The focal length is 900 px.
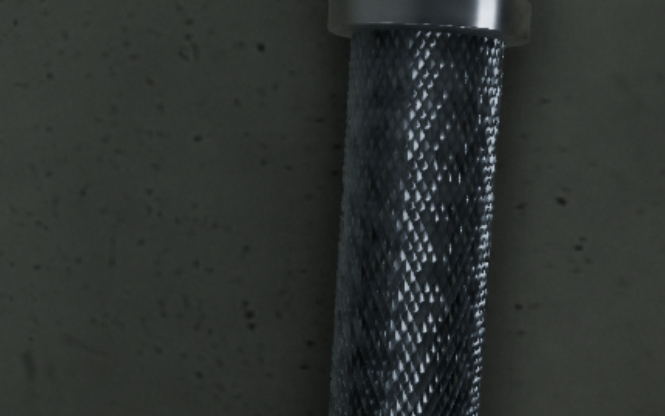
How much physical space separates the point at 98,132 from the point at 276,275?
0.147ft

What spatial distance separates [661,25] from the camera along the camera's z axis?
15.9cm

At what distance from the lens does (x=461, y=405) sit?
14.6cm

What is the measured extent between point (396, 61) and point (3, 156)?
88 millimetres

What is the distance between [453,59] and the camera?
138mm

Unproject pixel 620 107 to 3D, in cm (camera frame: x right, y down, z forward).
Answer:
(5.3, -1.8, 16.1)

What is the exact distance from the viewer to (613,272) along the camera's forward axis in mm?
164

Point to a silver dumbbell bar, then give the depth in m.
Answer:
(417, 81), 0.138 m

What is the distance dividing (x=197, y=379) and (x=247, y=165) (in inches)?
1.69

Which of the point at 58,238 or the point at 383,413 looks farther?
the point at 58,238

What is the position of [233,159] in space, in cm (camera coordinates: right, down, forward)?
(-1.9, -0.9, 17.5)

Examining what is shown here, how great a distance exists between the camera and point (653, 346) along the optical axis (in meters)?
0.164

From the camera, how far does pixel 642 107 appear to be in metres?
0.160

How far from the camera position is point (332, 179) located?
6.76 inches

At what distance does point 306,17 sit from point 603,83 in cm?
5.7

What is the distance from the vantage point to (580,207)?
16.4cm

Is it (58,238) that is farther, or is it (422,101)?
(58,238)
